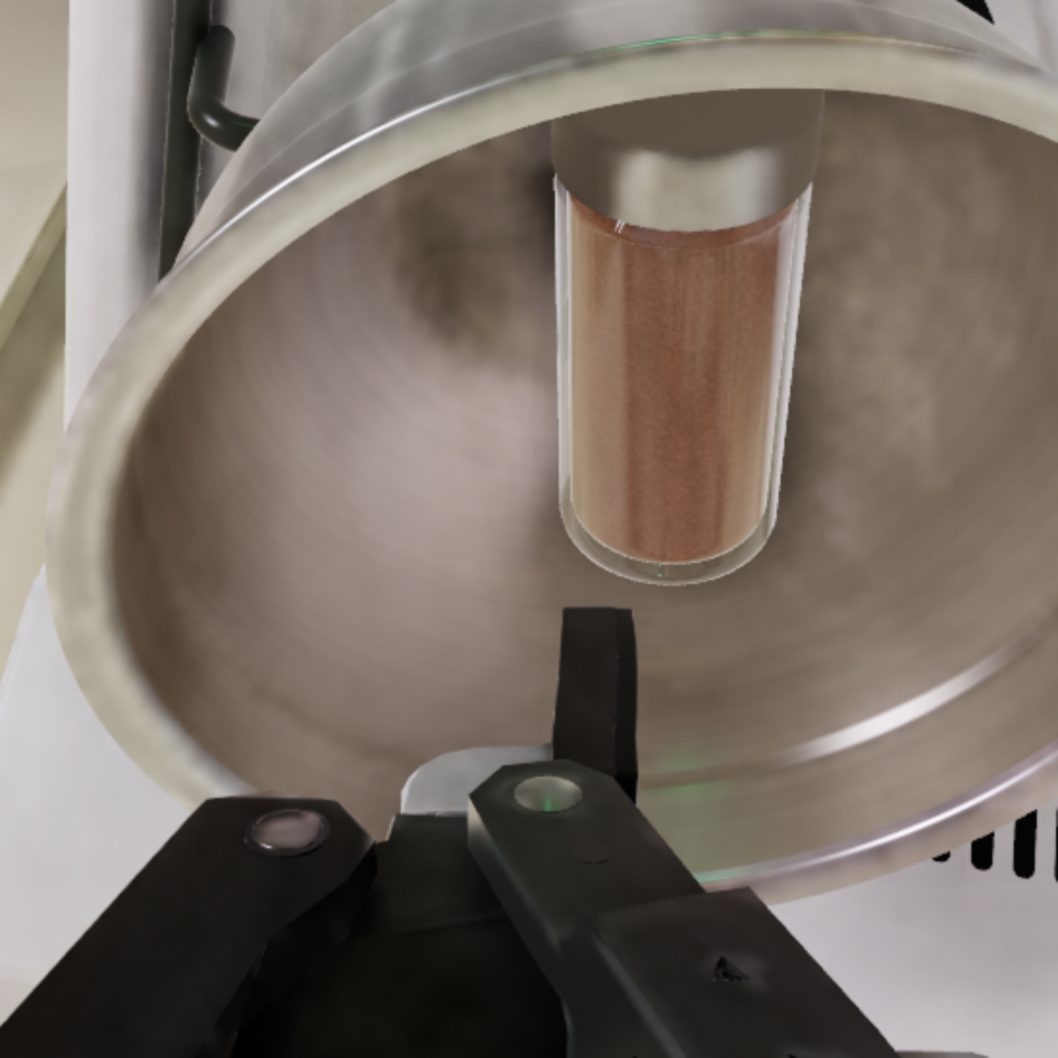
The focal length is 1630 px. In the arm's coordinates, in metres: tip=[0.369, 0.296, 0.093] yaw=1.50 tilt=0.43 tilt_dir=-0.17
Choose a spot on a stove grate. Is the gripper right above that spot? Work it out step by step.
Stove grate: pixel (203, 52)
Where the gripper would land: (819, 48)
Gap right in the image ≈ -0.111 m
Gap up in the image ≈ -0.019 m
Image right, in the arm's axes = (cos(yaw), sin(yaw)) = (cos(1.50), sin(1.50)) = (0.071, 0.997)
Image up, in the arm's axes = (-sin(yaw), cos(yaw)) = (-0.997, 0.071)
Move = gap right × image right + gap up × image up = -0.111 × (0.071, 0.997) + (-0.019) × (-0.997, 0.071) = (0.011, -0.112) m
Goal = tip + move = (0.369, 0.296) + (0.011, -0.112) = (0.380, 0.184) m
Distance to move = √(0.011² + (-0.112)²) = 0.113 m
Lined up (within 0.02 m)? 0.113 ≥ 0.02, so no
